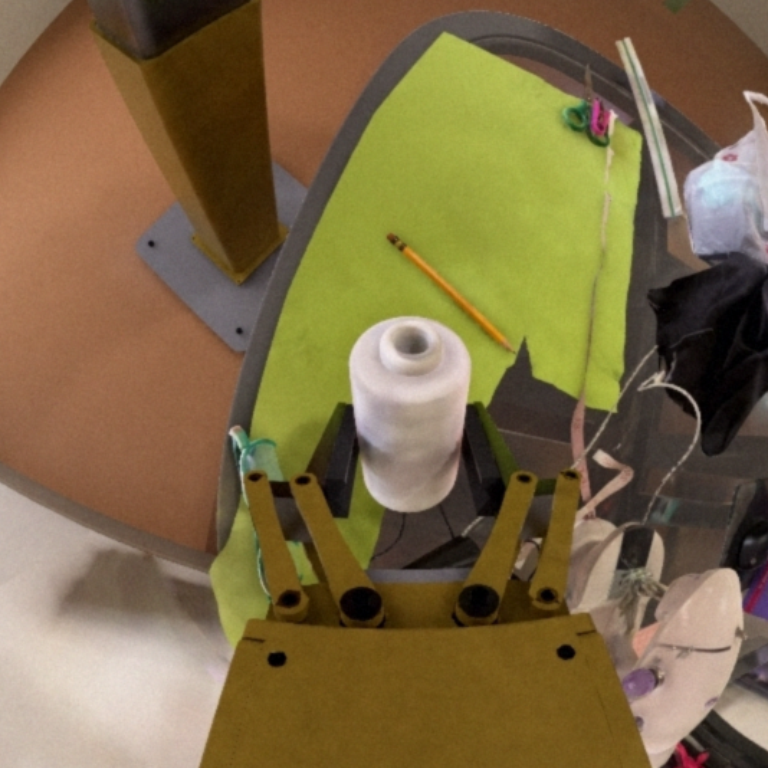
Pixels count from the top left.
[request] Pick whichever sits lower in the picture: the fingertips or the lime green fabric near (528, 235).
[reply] the fingertips
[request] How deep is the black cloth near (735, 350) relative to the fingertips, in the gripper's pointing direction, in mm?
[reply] 130 mm
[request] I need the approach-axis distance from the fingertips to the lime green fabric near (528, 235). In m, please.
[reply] 0.177 m
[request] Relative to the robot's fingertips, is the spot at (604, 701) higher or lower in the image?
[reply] lower
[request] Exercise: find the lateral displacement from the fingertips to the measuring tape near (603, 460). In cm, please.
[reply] 18.3 cm to the right
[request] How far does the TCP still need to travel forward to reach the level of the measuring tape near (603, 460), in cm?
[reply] 9.3 cm
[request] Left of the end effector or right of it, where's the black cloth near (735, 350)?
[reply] right
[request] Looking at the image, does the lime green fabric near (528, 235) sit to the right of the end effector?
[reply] yes
